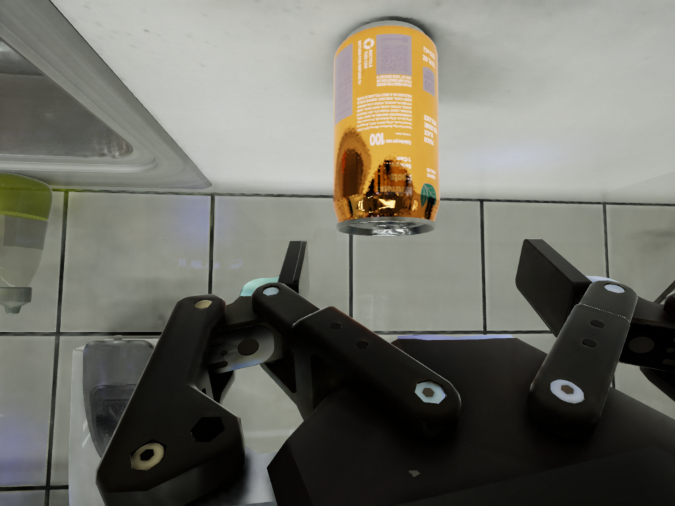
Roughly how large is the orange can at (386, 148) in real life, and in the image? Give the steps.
Real span ≈ 10.9 cm
Endpoints: (386, 20), (386, 235)
Apparent span = 235 − 20 = 215 px
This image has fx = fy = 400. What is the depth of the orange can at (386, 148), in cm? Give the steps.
Depth = focal length × real span ÷ apparent span = 400 × 10.9 ÷ 215 = 20.3 cm
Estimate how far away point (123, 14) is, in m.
0.199
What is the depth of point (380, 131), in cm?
19.2
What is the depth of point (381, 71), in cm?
19.4
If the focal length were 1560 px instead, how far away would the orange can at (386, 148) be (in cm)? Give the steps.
Depth = focal length × real span ÷ apparent span = 1560 × 10.9 ÷ 215 = 79.1 cm
